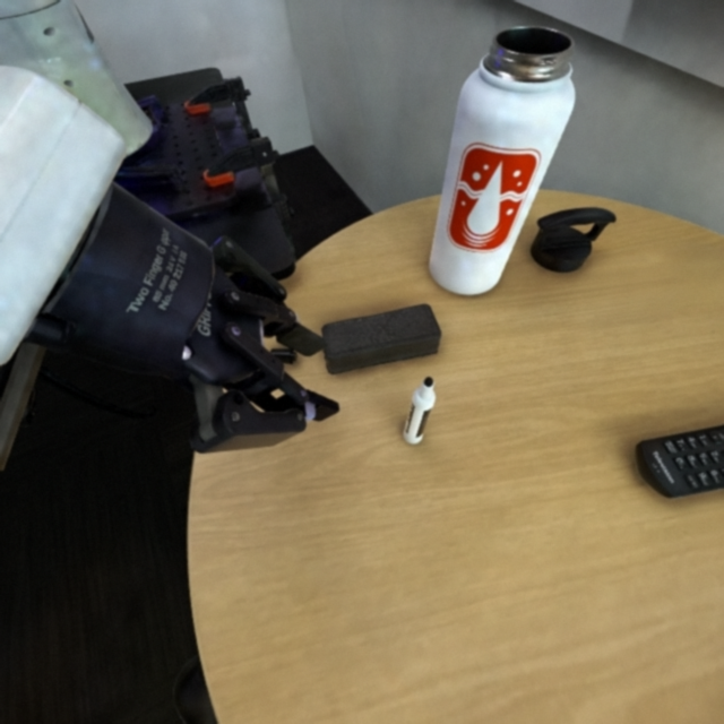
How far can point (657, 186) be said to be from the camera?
1.789 feet

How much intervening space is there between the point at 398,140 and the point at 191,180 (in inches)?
33.65

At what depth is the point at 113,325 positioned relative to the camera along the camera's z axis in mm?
135

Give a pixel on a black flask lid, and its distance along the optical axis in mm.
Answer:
(558, 242), 439 mm

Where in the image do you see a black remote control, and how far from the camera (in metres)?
(674, 463), 0.299 metres

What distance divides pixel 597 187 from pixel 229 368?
0.736 meters

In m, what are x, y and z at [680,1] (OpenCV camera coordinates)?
(0.386, -0.437, 0.424)

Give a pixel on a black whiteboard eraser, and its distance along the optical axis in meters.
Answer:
(364, 339), 0.368 meters

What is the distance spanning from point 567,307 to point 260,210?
0.413 meters

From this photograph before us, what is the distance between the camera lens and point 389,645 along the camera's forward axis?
261 mm

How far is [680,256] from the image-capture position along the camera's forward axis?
457mm

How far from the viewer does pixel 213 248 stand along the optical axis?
22.5 centimetres

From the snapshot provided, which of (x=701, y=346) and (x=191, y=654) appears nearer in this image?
(x=701, y=346)

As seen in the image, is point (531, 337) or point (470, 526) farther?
point (531, 337)

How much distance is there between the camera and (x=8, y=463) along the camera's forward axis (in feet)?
3.347

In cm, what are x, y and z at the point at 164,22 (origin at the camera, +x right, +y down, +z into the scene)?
(-71.5, -123.1, 126.6)

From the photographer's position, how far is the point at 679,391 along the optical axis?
1.180 feet

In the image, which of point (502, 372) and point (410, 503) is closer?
point (410, 503)

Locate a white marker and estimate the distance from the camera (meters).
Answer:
(414, 422), 0.294 meters

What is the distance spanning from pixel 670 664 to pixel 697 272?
1.420 feet

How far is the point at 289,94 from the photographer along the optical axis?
162.5 centimetres

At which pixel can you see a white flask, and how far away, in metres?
(537, 92), 0.257 metres
